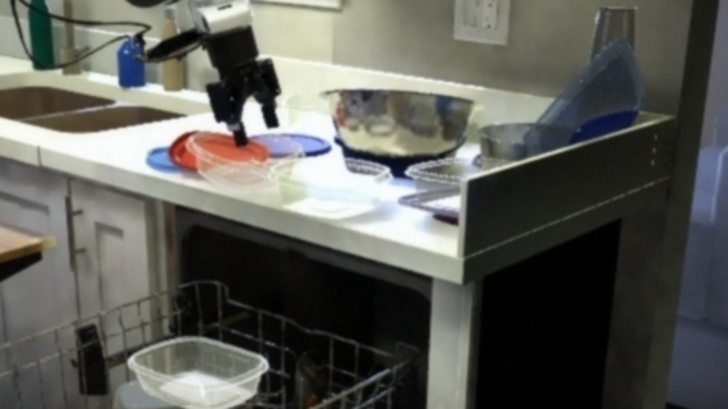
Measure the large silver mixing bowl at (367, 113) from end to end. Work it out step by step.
Actual span ≈ 22.9 cm
Edges: (333, 120), (467, 127)
Span in pixels = sqrt((467 - 333)^2 + (127 - 120)^2) = 134 px
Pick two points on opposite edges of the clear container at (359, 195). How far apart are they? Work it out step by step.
Actual span ≈ 15.7 cm
Edges: (280, 187), (381, 187)
Span in pixels = 381 - 280 = 101 px
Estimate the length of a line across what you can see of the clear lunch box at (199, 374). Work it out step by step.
Actual span ≈ 21.5 cm
Edges: (132, 354), (256, 391)
Span in pixels = sqrt((256 - 132)^2 + (391 - 354)^2) = 129 px
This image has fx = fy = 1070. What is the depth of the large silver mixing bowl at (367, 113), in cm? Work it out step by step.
Depth = focal length * actual span / span in pixels = 1070 * 22.9 / 134 = 182.9 cm
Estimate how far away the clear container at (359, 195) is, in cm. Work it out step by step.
Depth = focal length * actual span / span in pixels = 1070 * 15.7 / 101 = 166.3 cm
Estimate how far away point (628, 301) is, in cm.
206.5
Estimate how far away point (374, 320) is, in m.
2.467
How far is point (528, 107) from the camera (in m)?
2.070
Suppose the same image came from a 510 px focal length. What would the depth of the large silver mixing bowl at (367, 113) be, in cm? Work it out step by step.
Depth = focal length * actual span / span in pixels = 510 * 22.9 / 134 = 87.2 cm
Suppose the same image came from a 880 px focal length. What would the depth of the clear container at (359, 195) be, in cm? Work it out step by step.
Depth = focal length * actual span / span in pixels = 880 * 15.7 / 101 = 136.8 cm
